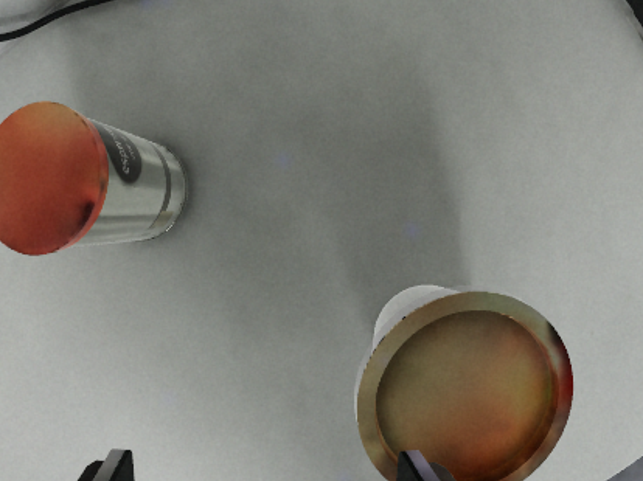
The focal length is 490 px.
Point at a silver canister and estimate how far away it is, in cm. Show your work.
Location: (160, 188)
Opposite edges: (125, 241), (140, 138)
Apparent span = √((140 - 125)² + (241 - 138)²) = 104 px
Actual span ≈ 6.4 cm
Depth = focal length · actual span / apparent span = 490 · 6.4 / 104 = 30.2 cm
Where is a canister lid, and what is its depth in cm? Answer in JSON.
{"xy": [47, 211], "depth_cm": 21.5}
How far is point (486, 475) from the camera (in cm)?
20.4
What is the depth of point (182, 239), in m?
0.34
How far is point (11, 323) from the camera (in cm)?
38.1
